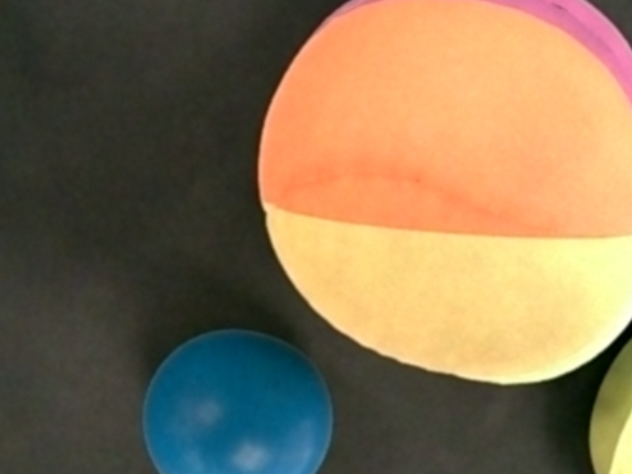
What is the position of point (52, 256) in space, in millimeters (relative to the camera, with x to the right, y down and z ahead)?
(-99, 7, 219)

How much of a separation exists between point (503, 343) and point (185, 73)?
0.477 ft

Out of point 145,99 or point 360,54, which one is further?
point 145,99

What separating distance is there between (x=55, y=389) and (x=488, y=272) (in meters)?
0.18

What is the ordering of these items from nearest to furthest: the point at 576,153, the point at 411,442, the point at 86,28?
the point at 576,153 → the point at 86,28 → the point at 411,442

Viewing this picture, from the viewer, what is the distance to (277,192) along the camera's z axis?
142 mm

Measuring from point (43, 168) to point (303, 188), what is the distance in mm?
129

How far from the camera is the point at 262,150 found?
0.15 meters

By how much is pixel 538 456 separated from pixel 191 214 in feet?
0.56

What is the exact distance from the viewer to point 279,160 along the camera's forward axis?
13.8 cm

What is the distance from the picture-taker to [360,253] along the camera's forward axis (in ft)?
0.41

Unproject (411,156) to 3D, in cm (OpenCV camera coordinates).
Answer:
(1.8, -1.5, 11.4)

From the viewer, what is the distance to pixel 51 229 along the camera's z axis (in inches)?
8.57

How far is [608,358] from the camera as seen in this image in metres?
0.23

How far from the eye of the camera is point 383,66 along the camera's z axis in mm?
119

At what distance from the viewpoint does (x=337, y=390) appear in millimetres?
228
